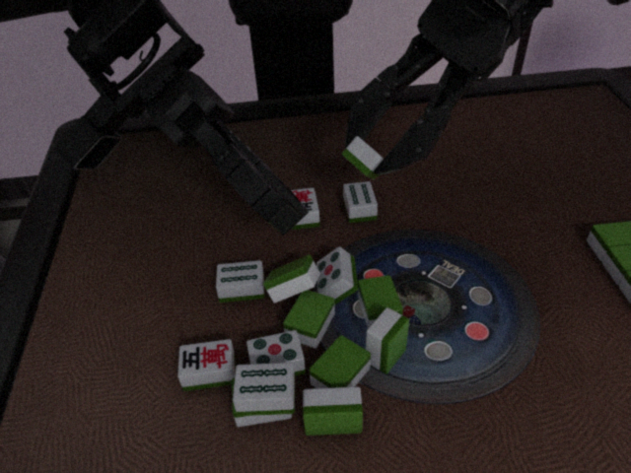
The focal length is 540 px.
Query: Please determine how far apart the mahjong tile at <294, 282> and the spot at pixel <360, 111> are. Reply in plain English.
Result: Close to 18.8 centimetres.
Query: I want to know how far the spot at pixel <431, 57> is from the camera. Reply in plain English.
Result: The spot at pixel <431, 57> sits about 53.0 centimetres away.
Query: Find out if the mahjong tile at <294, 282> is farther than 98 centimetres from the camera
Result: no
